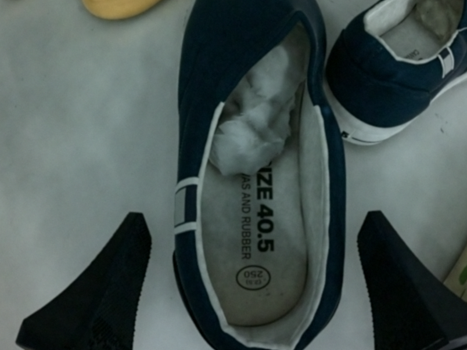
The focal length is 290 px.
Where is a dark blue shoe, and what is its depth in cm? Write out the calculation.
Pixel: (280, 299)
Edges: (178, 153), (344, 158)
Span in pixels = sqrt((344 - 178)**2 + (158 - 153)**2) = 166 px
Physical span ~ 6.9 cm
Distance from the camera = focal length * physical span / span in pixels = 290 * 6.9 / 166 = 12.1 cm
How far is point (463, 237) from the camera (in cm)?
15.3
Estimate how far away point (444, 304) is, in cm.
6.9
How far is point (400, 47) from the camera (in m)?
0.186
